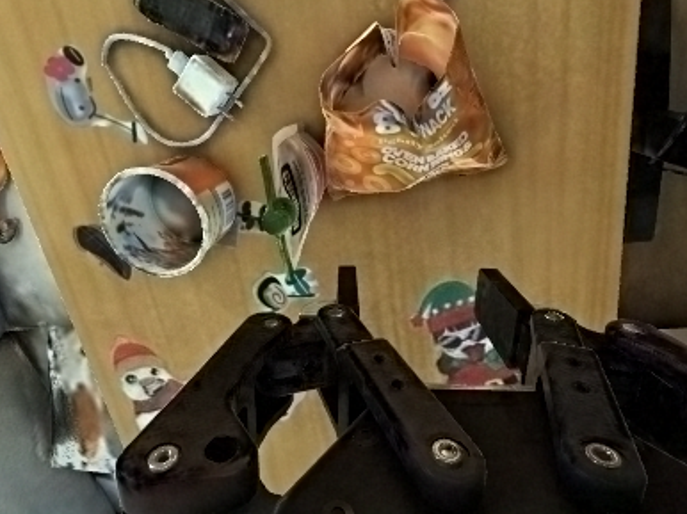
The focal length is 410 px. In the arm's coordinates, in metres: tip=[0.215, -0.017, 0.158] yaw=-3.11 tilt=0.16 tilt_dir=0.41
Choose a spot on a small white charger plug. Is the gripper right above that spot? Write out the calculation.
Small white charger plug: at (203, 77)
Spot straight below the gripper: (409, 189)
Error right in the image ≈ -0.148 m
Error up in the image ≈ 0.079 m
Image right, in the arm's axes = (cos(yaw), sin(yaw)) = (cos(-3.11), sin(-3.11)) = (-1.000, -0.032)
Image up, in the arm's axes = (-sin(yaw), cos(yaw)) = (0.032, -1.000)
Move = error right × image right + error up × image up = -0.148 × (-1.000, -0.032) + 0.079 × (0.032, -1.000) = (0.151, -0.074) m
New position = tip + move = (0.215, -0.017) + (0.151, -0.074) = (0.366, -0.091) m
Length of the move = √(0.151² + (-0.074)²) = 0.168 m
Lined up (within 0.02 m)? 0.168 ≥ 0.02, so no
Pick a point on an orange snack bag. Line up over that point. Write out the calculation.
Orange snack bag: at (433, 96)
Spot straight below the gripper: (409, 189)
Error right in the image ≈ 0.005 m
Error up in the image ≈ 0.072 m
Image right, in the arm's axes = (cos(yaw), sin(yaw)) = (cos(-3.11), sin(-3.11)) = (-1.000, -0.032)
Image up, in the arm's axes = (-sin(yaw), cos(yaw)) = (0.032, -1.000)
Move = error right × image right + error up × image up = 0.005 × (-1.000, -0.032) + 0.072 × (0.032, -1.000) = (-0.003, -0.072) m
New position = tip + move = (0.215, -0.017) + (-0.003, -0.072) = (0.212, -0.089) m
Length of the move = √((-0.003)² + (-0.072)²) = 0.072 m
Lined up to begin with (within 0.02 m)? 0.072 ≥ 0.02, so no
